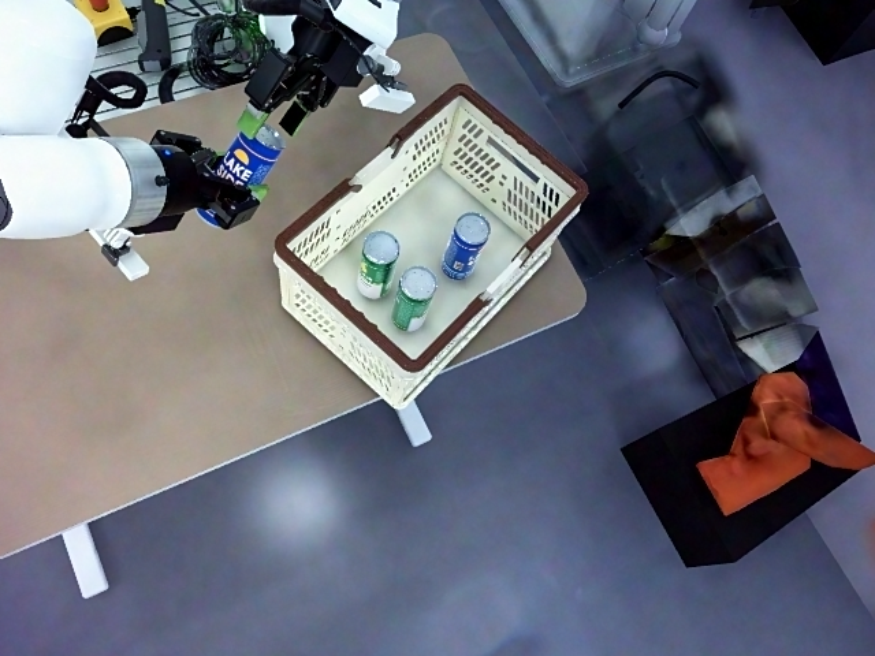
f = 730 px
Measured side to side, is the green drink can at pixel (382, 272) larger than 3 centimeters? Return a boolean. true
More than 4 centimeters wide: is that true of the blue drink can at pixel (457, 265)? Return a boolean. true
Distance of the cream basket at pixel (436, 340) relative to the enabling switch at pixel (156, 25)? That's roughly 90.8 centimeters.
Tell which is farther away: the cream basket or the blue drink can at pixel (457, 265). The blue drink can lies farther out.
